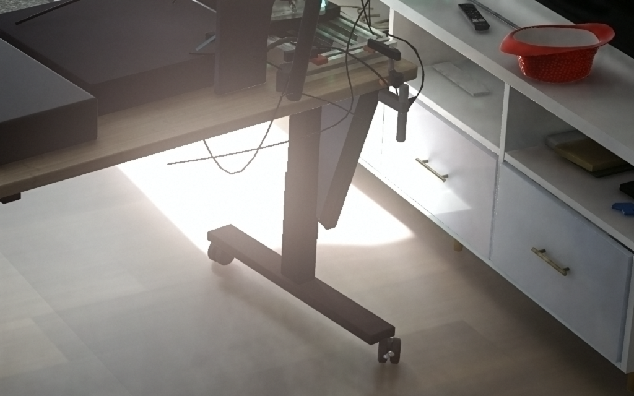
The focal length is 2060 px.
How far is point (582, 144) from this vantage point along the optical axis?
479.6cm

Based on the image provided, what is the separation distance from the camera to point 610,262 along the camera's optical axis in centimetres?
447.0

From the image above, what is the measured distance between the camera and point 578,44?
15.487 ft

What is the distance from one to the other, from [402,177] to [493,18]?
0.50 metres

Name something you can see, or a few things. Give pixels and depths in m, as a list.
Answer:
- light grey slab [449,72]: 5.214 m
- dark rectangular panel [236,28]: 4.209 m
- black tv remote [470,14]: 4.995 m
- red container [575,52]: 4.603 m

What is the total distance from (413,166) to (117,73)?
4.081 ft

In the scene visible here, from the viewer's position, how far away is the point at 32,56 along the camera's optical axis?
424.4 cm

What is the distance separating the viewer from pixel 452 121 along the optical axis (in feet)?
16.38

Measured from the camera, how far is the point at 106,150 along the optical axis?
399.6 centimetres

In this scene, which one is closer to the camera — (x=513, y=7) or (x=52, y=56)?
(x=52, y=56)

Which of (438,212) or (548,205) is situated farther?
(438,212)

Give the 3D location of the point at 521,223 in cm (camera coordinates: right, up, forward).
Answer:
(47.2, -6.0, 477.4)

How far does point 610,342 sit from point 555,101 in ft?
1.79

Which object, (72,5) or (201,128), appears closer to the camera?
(201,128)

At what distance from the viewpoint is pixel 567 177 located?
4.69 meters

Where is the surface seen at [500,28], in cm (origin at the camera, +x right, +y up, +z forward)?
(44.2, 41.0, 496.8)

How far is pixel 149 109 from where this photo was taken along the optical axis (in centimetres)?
417.7

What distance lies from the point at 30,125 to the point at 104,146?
0.17m
